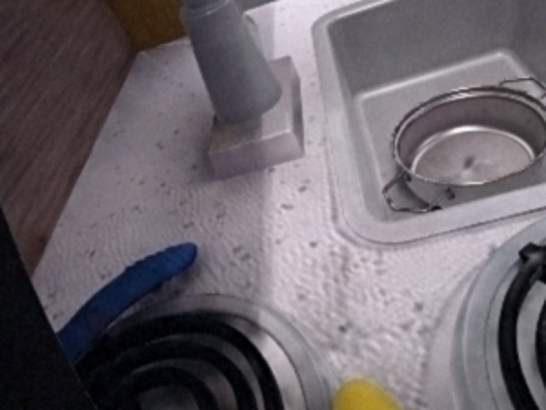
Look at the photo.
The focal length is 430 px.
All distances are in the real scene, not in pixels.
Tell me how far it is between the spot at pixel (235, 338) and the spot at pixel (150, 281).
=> 5.4 cm
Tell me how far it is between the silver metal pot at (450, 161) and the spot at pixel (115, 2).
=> 33.3 cm
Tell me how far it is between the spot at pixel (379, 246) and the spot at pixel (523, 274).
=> 6.3 cm
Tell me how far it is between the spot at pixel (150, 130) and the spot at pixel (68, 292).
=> 14.2 cm
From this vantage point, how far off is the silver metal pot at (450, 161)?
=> 29.2 cm
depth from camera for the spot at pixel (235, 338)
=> 14.9 cm
